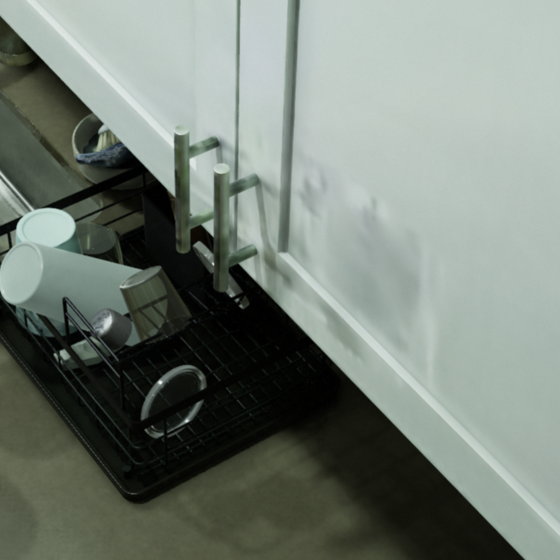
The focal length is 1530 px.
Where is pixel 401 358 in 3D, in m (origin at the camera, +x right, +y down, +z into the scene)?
(0.089, 0.058, 1.122)

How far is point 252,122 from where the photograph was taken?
115.3 cm

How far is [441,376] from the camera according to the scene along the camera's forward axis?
1.084 meters

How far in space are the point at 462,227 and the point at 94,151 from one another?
43.04 inches

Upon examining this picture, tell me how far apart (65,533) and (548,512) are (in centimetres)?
70.8

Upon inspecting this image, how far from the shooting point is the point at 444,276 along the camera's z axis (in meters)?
1.027

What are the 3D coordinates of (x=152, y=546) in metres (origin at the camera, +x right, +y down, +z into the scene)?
(-0.134, 0.280, 1.598)

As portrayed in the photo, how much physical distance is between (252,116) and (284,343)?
0.682m

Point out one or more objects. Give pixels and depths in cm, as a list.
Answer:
- clear tumbler (156,294): 153.8 cm

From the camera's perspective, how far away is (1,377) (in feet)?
5.760

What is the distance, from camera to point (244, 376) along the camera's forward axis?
64.03 inches

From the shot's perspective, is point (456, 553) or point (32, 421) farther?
point (32, 421)

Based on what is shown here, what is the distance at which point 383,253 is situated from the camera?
1.082 meters

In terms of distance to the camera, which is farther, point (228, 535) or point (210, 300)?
point (210, 300)

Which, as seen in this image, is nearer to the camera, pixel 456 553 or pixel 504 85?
pixel 504 85

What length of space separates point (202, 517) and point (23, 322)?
1.096 feet

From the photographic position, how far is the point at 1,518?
1617mm

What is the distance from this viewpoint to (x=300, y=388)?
1.732m
